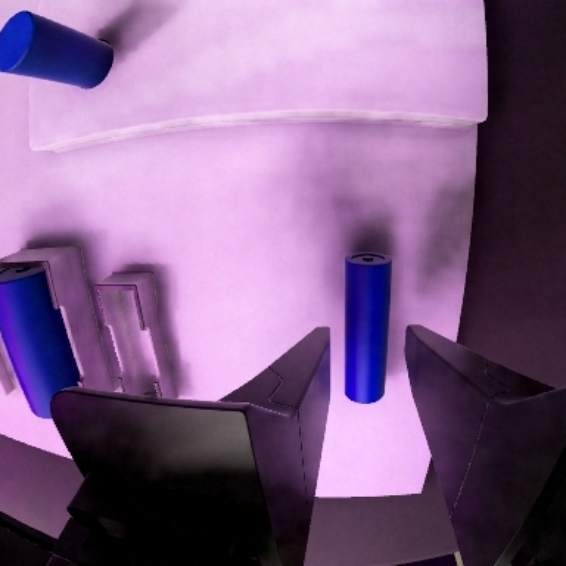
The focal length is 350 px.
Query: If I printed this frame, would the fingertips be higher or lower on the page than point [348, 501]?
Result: higher
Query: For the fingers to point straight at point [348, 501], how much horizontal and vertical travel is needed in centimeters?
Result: 0.2 cm to the left; 11.2 cm down
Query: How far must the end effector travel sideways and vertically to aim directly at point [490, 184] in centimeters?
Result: 4.4 cm to the right; 4.8 cm up
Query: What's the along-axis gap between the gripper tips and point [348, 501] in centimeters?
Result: 2.1 cm
